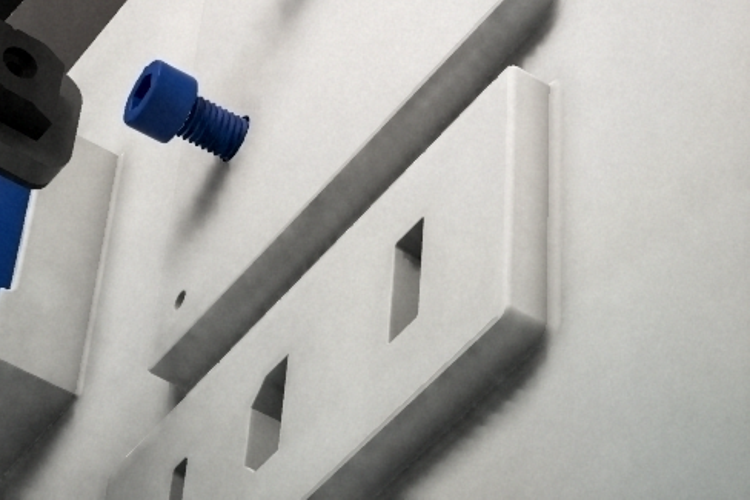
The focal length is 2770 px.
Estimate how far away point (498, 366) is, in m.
0.366
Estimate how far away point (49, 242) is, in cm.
54.6
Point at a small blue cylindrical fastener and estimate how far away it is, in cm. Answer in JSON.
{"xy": [165, 113], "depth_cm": 47.9}
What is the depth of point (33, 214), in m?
0.548
